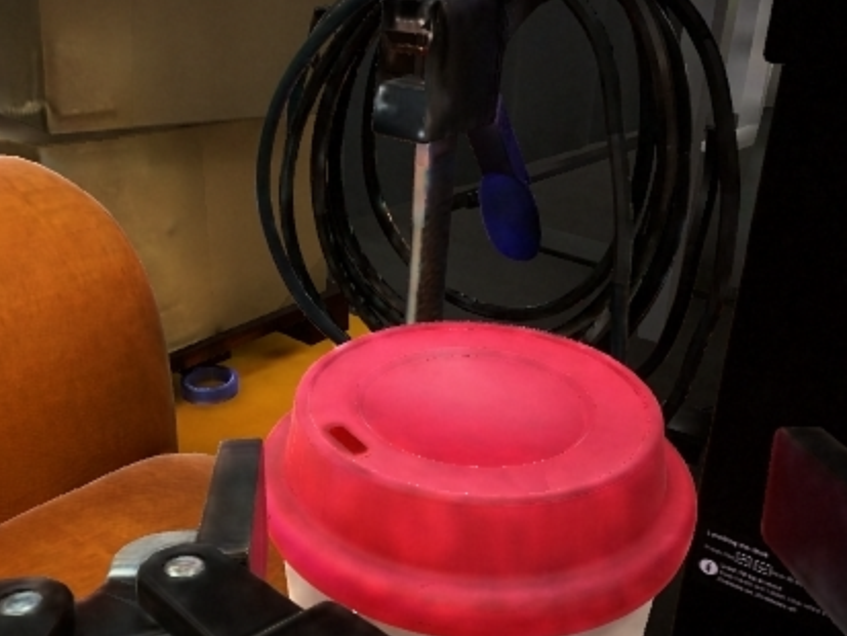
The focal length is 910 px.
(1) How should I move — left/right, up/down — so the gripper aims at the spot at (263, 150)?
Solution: Left by 55 millimetres, then up by 34 millimetres.
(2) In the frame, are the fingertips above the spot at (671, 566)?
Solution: Yes.
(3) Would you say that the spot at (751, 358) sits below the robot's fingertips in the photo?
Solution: No.
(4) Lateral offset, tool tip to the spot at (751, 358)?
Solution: Right by 133 millimetres.
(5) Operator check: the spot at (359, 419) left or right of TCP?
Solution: Left.
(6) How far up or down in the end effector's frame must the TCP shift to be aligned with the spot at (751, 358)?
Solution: Down by 44 millimetres.
